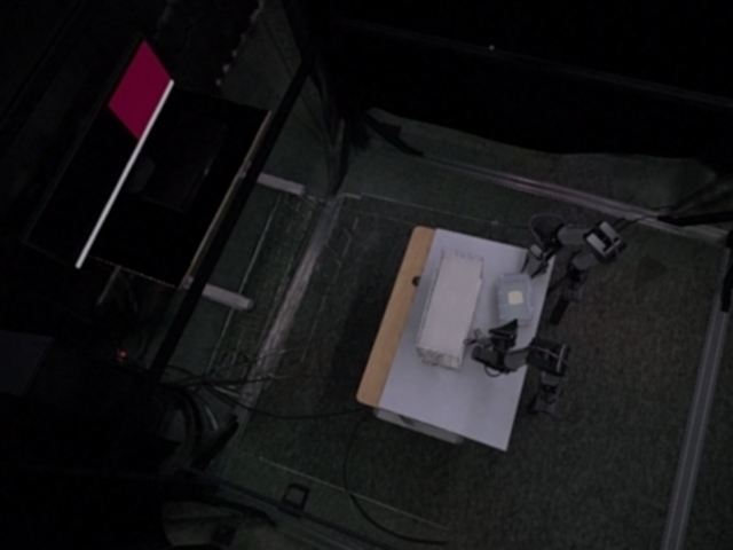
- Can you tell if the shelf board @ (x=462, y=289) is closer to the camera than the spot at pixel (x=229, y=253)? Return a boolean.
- true
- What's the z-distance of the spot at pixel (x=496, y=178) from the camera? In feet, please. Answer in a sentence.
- In this image, the depth of the spot at pixel (x=496, y=178) is roughly 10.5 ft.
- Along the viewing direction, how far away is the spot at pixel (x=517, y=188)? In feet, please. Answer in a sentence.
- The estimated depth of the spot at pixel (x=517, y=188) from the camera is 10.4 ft.
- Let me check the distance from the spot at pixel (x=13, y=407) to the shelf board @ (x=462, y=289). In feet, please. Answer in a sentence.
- The vector from the spot at pixel (x=13, y=407) to the shelf board @ (x=462, y=289) has a length of 5.2 ft.
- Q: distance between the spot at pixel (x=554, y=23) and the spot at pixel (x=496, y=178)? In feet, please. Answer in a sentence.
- The direct distance between the spot at pixel (x=554, y=23) and the spot at pixel (x=496, y=178) works out to 3.1 ft.
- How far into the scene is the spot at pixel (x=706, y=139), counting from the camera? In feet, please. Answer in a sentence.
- The spot at pixel (x=706, y=139) lies at roughly 9.5 ft from the camera.
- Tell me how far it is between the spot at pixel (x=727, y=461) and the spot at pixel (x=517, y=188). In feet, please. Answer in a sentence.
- The 3D distance between the spot at pixel (x=727, y=461) and the spot at pixel (x=517, y=188) comes to 5.3 ft.
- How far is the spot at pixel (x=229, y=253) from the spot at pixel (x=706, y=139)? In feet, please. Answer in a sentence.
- The spot at pixel (x=229, y=253) and the spot at pixel (x=706, y=139) sit about 8.5 ft from each other.
